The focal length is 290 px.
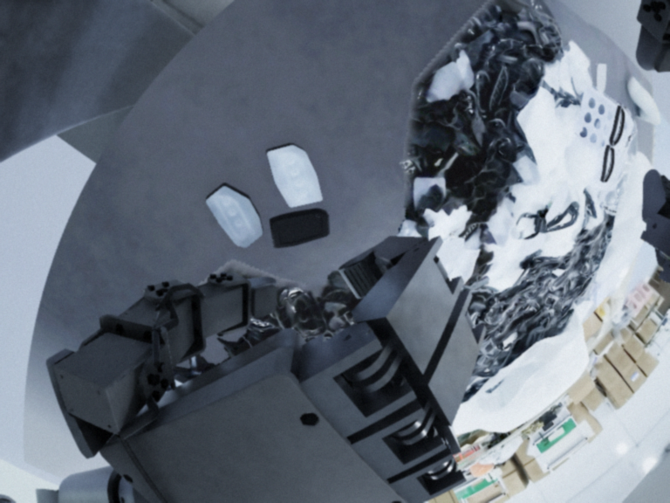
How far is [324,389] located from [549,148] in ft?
0.92

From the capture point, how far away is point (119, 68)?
0.18 metres

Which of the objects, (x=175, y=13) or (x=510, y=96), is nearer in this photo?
(x=510, y=96)

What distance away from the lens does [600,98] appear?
0.787 feet

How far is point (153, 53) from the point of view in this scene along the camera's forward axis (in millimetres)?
233

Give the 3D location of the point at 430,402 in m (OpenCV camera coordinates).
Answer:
(0.033, 0.052, 0.087)

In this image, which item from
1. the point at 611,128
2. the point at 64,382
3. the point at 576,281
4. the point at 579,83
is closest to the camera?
the point at 64,382

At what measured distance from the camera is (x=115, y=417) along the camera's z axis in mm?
62

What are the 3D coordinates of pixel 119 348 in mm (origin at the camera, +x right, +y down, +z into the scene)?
(-81, 36, 83)

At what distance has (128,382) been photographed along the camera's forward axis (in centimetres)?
7.2

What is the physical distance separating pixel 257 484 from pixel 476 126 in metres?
0.28

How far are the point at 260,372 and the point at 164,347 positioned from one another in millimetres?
49

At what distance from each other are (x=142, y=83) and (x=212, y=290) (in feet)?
1.06

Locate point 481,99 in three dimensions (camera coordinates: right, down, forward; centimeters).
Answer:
(12.9, -13.4, 20.8)

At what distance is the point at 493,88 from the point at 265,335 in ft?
1.08

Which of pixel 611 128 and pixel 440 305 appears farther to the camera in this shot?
pixel 611 128

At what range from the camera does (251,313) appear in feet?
0.56

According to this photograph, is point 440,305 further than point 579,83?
No

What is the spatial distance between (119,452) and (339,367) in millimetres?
98

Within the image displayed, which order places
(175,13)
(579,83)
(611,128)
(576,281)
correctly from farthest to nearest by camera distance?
(576,281)
(175,13)
(611,128)
(579,83)

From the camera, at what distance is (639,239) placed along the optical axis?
43.1 centimetres

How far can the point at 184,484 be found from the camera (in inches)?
2.90

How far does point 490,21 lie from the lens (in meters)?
0.16
